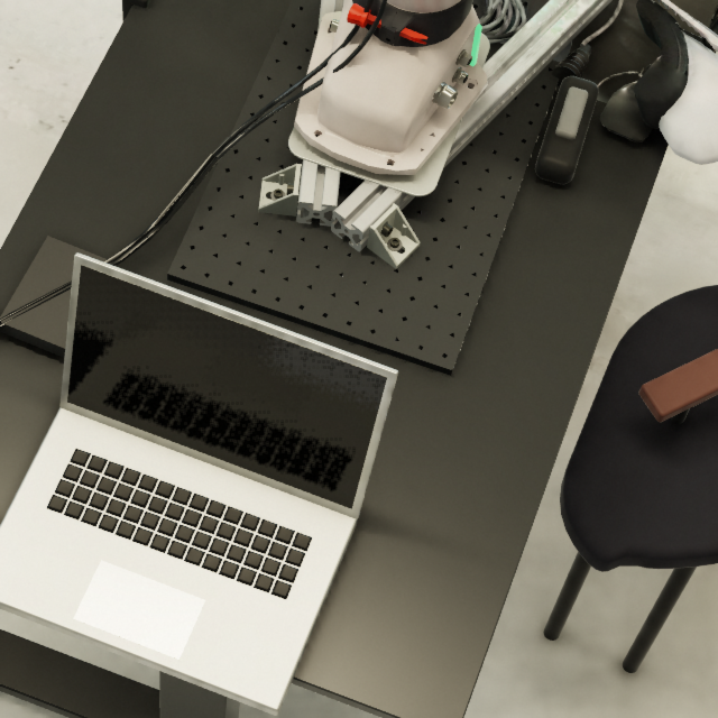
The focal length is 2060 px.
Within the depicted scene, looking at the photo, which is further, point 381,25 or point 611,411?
point 611,411

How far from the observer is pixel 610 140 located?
2.218m

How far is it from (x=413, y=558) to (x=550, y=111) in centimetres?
55.1

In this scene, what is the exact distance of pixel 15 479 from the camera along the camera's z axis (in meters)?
1.971

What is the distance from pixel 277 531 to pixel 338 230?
338 millimetres

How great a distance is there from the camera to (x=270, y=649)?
1.895m

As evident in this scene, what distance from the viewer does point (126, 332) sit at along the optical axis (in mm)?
1890

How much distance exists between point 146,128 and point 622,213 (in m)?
0.511

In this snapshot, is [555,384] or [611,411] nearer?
[555,384]

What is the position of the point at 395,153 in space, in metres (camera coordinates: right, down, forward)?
(0.037, -0.209, 2.095)

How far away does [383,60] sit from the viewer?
6.716ft

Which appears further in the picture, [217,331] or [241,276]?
[241,276]

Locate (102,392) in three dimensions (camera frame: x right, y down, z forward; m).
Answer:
(-0.244, 0.031, 1.958)

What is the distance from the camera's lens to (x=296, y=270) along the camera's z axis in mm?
2094

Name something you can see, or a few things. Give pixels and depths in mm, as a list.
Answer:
- switch (565,129): 2166 mm
- laptop (157,549): 1932 mm
- chair (642,463): 2322 mm

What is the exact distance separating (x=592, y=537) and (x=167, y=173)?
2.018 ft

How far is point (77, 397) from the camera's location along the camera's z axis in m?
1.975

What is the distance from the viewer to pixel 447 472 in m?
2.012
